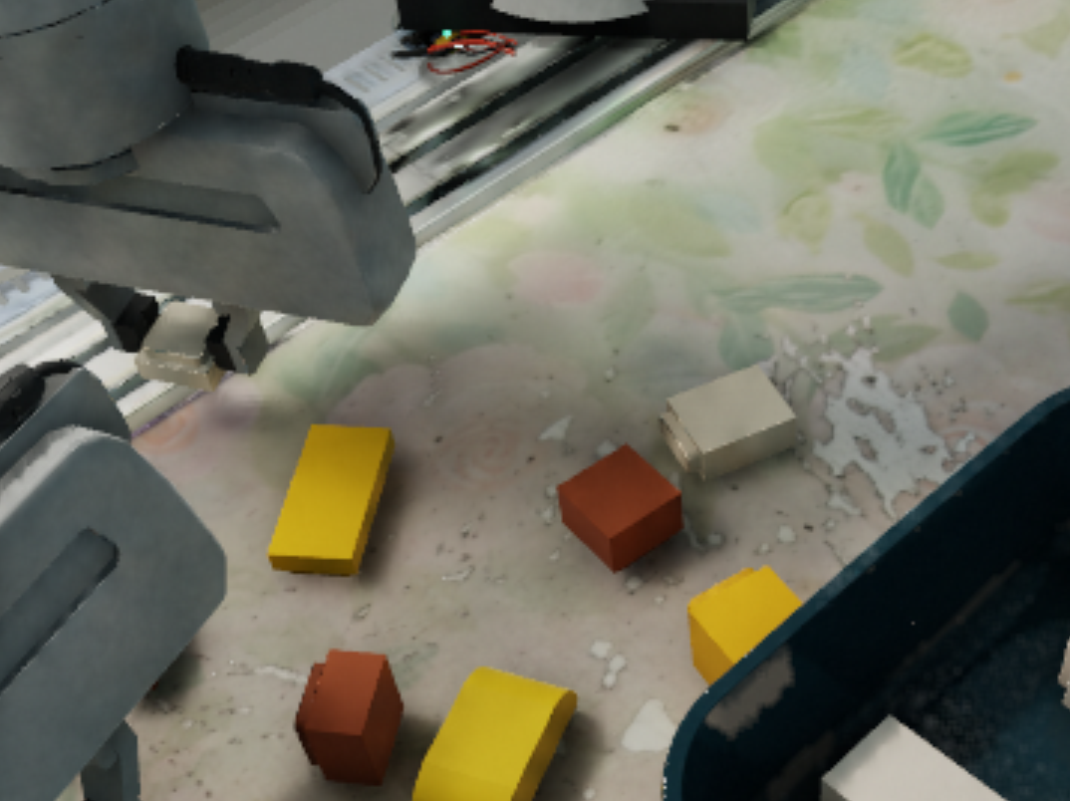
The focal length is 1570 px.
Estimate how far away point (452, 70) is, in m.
0.72
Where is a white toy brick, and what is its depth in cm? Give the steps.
Position in the image: (730, 437)
Opposite edges: (670, 446), (785, 401)
Span in the image = sqrt((785 - 670)**2 + (446 - 401)**2) = 123 px
Physical span ~ 4.6 cm
Depth = focal length * physical span / span in the image = 1570 * 4.6 / 123 = 58.7 cm
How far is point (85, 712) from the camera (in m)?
0.43
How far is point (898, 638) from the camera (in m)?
0.51
